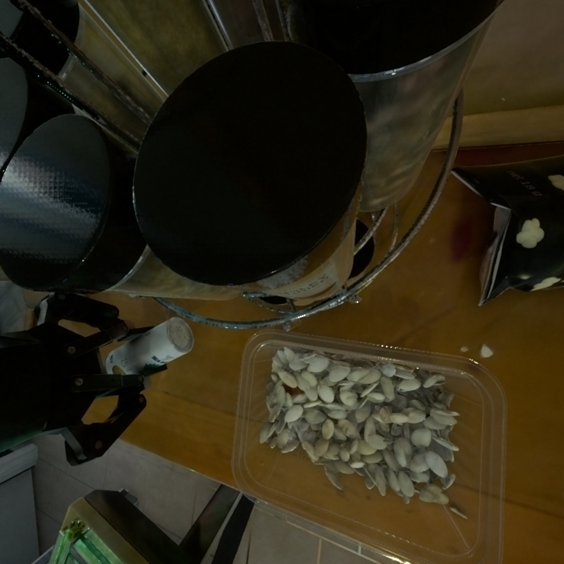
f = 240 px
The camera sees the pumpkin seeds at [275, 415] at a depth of 22.0 centimeters.
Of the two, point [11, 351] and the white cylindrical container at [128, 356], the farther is the white cylindrical container at [128, 356].
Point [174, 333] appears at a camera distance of 24.5 centimeters.
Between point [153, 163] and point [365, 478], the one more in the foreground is point [153, 163].
